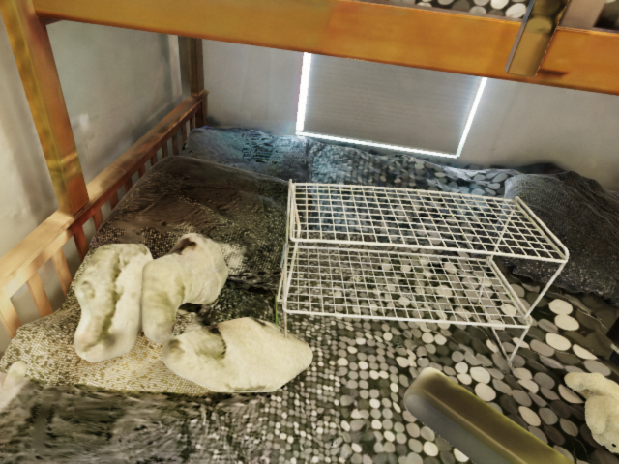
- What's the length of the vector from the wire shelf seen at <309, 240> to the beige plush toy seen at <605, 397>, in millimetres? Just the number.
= 735
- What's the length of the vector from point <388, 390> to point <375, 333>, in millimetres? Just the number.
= 165
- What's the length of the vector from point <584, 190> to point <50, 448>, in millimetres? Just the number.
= 1786
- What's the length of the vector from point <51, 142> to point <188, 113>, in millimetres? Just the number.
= 892
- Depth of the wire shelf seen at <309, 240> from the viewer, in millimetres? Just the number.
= 803
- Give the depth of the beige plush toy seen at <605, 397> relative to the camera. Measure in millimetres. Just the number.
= 930
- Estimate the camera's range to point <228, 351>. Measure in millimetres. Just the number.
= 853
